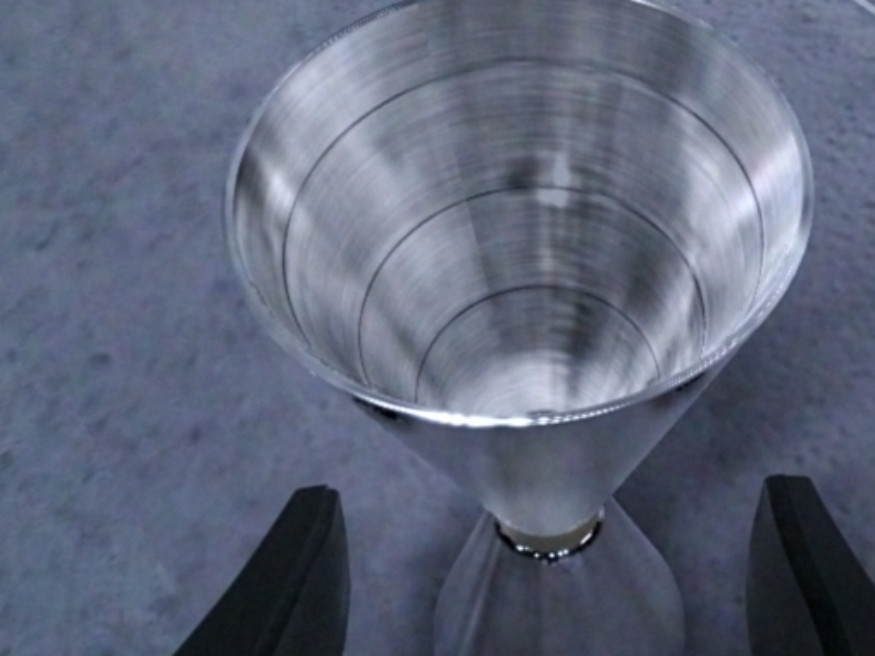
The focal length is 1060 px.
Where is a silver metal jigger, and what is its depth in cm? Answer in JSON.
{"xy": [400, 167], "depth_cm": 10.5}
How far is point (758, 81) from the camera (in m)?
0.091
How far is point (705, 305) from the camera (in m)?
0.103
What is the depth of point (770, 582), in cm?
12.5
